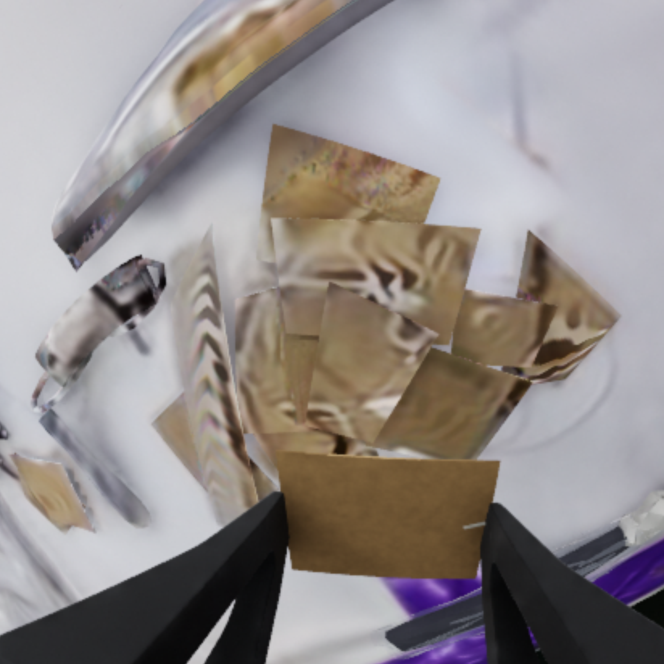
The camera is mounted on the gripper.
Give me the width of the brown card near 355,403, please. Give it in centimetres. roughly 3.8 cm
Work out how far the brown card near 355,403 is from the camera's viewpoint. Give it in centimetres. It's roughly 18.2 cm from the lens.
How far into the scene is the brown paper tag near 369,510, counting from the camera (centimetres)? It's about 10.4 cm away.
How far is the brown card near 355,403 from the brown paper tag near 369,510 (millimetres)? 80 mm
